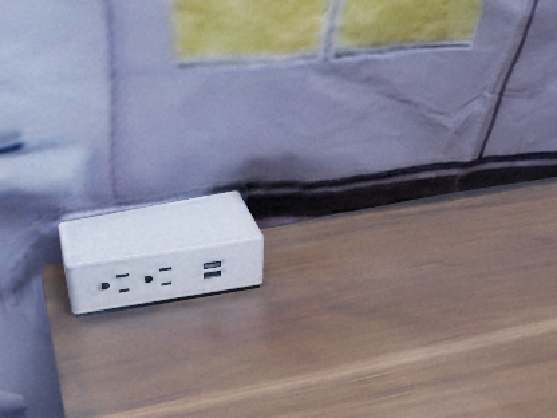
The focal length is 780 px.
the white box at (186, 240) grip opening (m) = 0.075
